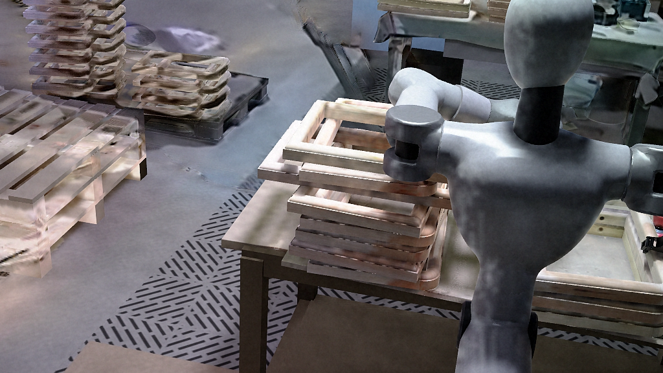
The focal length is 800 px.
**Can you tell how far the point at (386, 362) is from the camera? Roughly is fine.**
255 cm

**the point at (308, 359) further from lens than the point at (422, 131)
True or false?**
true

**depth from camera for the point at (509, 225)
Roughly is fine.**
143 cm

**Which one is less deep in the scene, the point at (575, 364) or the point at (610, 215)?**
the point at (610, 215)

**Give the depth of the point at (383, 111) relative to the camera. Roughly is fine.**
205 cm

**Between the point at (575, 364) and the point at (509, 225), what's the distance? Roughly is fine.**
137 cm

**Between the point at (610, 215) and the point at (422, 131), how far is it? Roughly is fine.**
92 cm

